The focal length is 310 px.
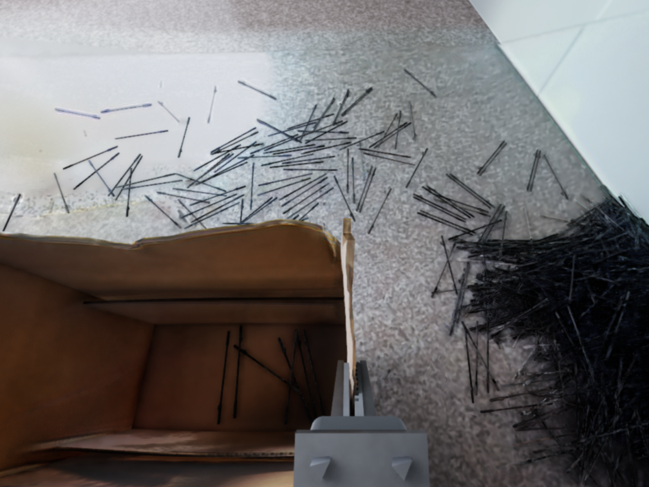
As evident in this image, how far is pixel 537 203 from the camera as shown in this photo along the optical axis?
0.605 metres

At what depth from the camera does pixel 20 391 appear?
0.291 m

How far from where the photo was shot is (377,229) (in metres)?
0.606

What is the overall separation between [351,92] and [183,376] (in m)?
0.694

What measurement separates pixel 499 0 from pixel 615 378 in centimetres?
90.3

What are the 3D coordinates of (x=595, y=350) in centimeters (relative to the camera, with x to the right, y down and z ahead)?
(44.3, 17.4, 46.6)

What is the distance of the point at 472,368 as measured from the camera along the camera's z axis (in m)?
0.493

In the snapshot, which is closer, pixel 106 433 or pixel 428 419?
pixel 106 433

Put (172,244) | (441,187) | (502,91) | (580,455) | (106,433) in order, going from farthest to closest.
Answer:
(502,91), (441,187), (580,455), (106,433), (172,244)

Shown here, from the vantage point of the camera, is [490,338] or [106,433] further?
[490,338]

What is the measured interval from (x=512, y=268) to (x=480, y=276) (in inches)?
2.31

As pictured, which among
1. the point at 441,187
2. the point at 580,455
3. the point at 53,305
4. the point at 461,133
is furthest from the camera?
the point at 461,133

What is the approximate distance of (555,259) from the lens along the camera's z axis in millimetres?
543

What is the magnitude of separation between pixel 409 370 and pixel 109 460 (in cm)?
39.5

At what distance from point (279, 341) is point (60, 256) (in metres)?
0.265

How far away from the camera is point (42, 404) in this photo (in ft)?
1.018

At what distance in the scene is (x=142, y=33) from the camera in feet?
2.921

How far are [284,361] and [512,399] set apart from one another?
14.52 inches

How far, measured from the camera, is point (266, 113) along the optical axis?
2.450 feet

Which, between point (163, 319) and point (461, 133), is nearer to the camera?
point (163, 319)

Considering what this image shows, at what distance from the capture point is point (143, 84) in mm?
810

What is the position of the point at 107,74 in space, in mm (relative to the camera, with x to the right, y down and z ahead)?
(-547, -430, 831)

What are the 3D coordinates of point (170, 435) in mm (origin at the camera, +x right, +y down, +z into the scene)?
(-182, 230, 384)
